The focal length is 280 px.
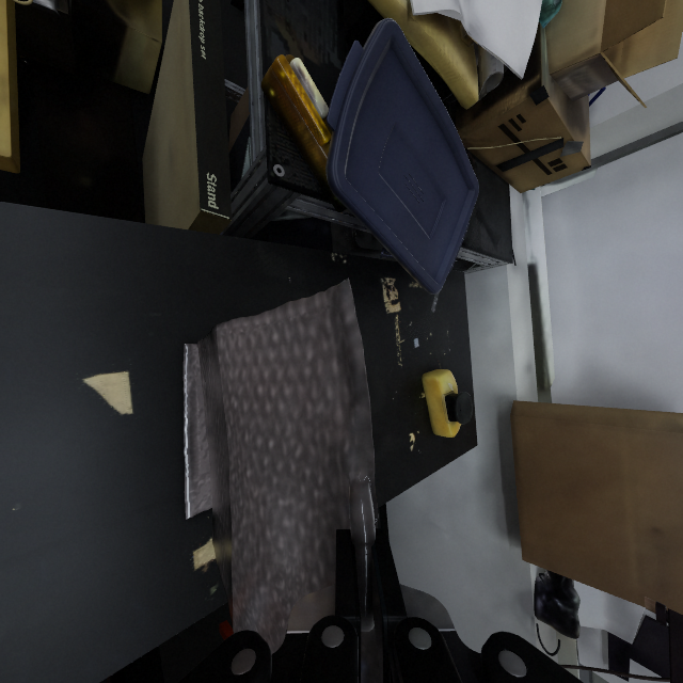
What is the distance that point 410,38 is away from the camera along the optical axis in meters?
0.421

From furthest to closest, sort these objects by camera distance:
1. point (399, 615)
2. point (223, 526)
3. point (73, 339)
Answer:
point (73, 339)
point (223, 526)
point (399, 615)

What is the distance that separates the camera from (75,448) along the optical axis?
29.3 centimetres

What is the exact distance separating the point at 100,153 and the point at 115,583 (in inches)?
45.10

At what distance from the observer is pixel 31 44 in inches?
30.02

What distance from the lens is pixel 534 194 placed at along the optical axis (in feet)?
3.449

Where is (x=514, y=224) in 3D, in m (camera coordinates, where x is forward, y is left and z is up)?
(1.026, -0.633, 0.426)

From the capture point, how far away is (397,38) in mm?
383

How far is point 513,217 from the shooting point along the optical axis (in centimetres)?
102.2

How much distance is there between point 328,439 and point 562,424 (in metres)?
0.995

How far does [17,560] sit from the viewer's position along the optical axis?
0.870 ft

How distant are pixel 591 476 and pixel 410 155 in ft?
3.230

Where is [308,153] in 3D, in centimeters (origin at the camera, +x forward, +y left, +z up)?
(37.7, 4.4, 25.2)

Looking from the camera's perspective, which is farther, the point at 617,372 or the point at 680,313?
the point at 617,372

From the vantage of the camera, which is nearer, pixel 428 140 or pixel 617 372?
pixel 428 140

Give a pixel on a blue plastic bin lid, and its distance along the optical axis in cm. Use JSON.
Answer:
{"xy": [375, 152], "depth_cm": 40.7}

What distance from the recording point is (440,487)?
1.247 m

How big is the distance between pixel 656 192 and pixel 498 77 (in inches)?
27.00
